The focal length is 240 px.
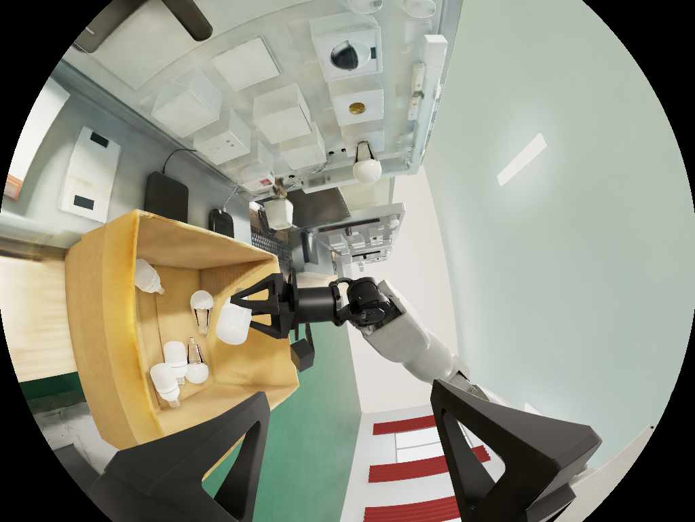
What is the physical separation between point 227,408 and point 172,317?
9.28 inches

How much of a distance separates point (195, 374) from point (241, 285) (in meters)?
0.236

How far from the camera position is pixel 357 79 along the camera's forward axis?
1.058 feet

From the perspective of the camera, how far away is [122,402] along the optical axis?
0.487ft

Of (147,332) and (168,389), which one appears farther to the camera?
(147,332)

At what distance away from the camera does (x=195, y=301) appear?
19.07 inches

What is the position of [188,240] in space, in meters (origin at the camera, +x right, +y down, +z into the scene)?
(-0.238, -0.031, 0.307)

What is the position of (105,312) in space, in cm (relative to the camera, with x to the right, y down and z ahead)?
(-26.0, 5.5, 16.2)

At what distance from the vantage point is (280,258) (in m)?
1.121

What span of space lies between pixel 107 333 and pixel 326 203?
92.3cm

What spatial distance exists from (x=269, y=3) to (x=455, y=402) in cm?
41.9

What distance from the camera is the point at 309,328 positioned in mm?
331

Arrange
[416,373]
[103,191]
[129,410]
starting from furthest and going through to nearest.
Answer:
[416,373] > [103,191] > [129,410]

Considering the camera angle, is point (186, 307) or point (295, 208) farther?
point (295, 208)

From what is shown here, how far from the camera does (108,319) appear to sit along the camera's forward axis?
160 mm

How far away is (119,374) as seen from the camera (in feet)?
0.494

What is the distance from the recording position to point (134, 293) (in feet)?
0.530
